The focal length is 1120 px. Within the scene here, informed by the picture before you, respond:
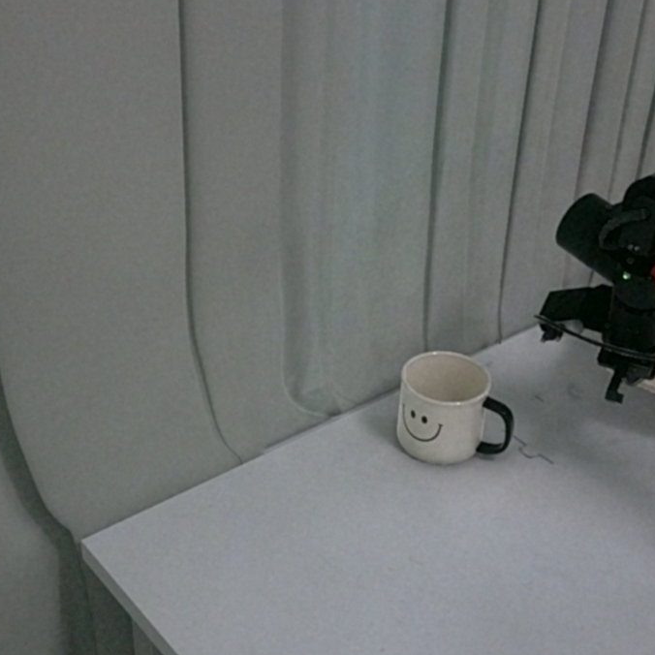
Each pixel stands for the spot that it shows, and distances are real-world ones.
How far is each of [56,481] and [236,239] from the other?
27.4cm

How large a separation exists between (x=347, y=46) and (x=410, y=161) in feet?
0.534

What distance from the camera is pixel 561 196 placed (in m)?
1.317

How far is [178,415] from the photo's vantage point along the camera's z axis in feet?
3.529

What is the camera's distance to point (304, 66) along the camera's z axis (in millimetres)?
978

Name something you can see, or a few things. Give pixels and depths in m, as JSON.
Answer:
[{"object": "cream mug", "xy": [457, 408], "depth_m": 1.130}]

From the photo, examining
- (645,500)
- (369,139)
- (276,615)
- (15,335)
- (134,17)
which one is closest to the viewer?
(134,17)

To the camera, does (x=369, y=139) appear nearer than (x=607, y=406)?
Yes

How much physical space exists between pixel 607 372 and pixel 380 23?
1.763 ft

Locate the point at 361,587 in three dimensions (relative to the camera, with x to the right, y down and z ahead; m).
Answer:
(0.032, 0.239, 1.026)

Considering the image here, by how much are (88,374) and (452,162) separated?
0.439m

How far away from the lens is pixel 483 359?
4.398ft

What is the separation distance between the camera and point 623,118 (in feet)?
4.395

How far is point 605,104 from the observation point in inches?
50.72

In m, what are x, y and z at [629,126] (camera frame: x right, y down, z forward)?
(0.362, -0.241, 1.341)

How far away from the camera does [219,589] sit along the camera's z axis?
1.018 m

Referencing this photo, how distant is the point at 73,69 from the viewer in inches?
32.94

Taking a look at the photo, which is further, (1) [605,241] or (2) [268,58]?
(1) [605,241]
